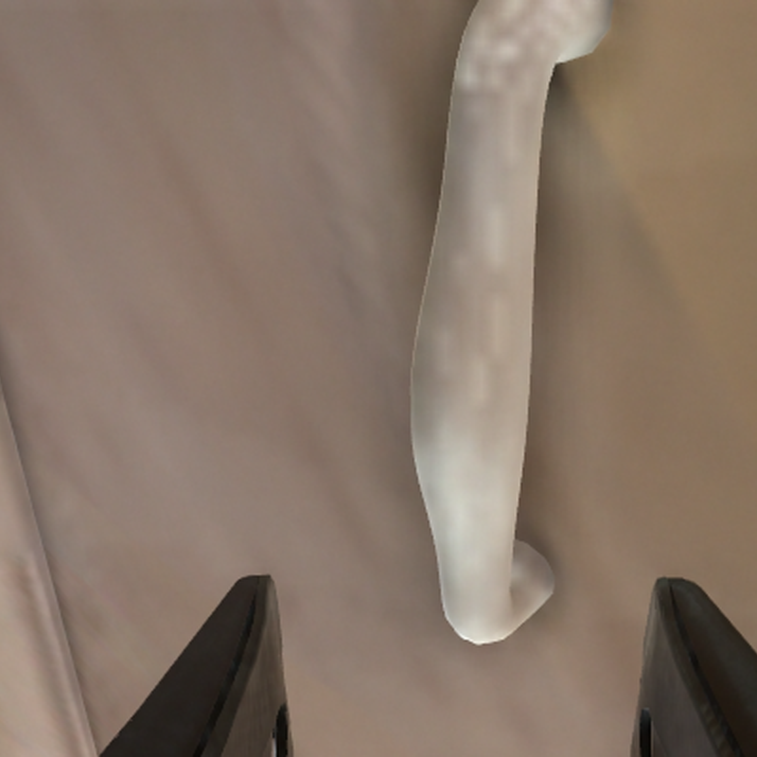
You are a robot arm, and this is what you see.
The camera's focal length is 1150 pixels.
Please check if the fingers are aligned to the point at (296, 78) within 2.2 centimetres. Nope.
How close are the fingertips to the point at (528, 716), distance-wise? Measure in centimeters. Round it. 10
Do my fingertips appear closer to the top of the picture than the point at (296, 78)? Nope.
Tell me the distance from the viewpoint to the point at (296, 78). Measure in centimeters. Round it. 16
